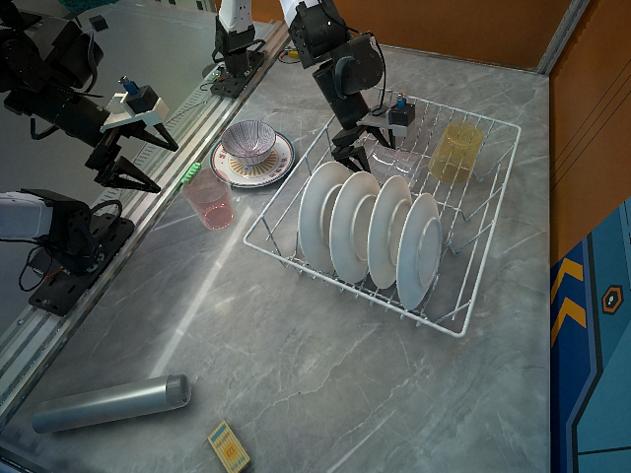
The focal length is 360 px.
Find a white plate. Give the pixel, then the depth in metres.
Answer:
(420, 246), 0.507 metres

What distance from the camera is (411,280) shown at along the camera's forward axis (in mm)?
511

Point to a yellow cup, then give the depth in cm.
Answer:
(456, 152), 65.2 cm

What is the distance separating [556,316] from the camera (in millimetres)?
613

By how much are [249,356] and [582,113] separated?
0.801 metres

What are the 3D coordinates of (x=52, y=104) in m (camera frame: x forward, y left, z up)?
(0.479, 0.346, 0.173)

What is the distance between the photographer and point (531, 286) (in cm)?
61.8

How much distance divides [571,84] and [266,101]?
2.366ft

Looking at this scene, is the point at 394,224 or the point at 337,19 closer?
the point at 394,224

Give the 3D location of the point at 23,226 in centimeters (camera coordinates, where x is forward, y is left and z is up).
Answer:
(49.4, 39.6, 1.4)

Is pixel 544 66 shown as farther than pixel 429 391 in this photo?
Yes

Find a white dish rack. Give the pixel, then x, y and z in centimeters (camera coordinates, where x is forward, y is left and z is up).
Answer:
[449,332], at (45.5, -16.7, -12.0)

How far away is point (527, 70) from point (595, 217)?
588 mm

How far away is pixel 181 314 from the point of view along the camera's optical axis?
59.5cm

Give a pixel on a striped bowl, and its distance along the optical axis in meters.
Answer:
(246, 151), 0.778 meters

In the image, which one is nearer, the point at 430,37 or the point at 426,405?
the point at 426,405

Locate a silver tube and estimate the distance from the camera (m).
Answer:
[122,398], 0.483 m

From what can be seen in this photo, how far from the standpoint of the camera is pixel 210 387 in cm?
53.1

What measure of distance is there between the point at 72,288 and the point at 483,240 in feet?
2.377

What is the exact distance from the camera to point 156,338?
57.3 cm

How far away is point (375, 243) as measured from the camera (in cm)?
51.2

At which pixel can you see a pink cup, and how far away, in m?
(218,214), 0.642 m

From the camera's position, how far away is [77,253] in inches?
23.11
